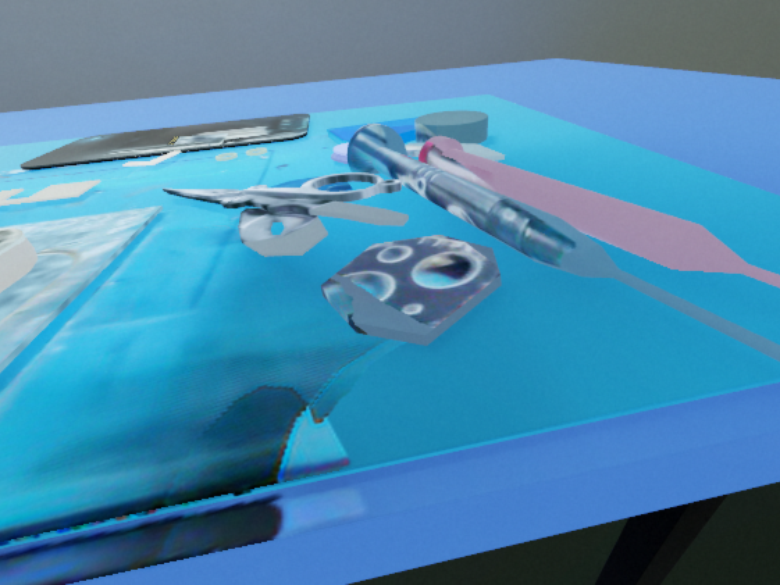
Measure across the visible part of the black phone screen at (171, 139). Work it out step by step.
True size ≈ 14.4 cm
Endpoints: (42, 155), (308, 124)
Apparent size = sqrt((308 - 42)^2 + (155 - 124)^2) = 268 px
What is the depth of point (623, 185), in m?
0.122
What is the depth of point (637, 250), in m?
0.081
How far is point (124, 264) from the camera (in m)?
0.101
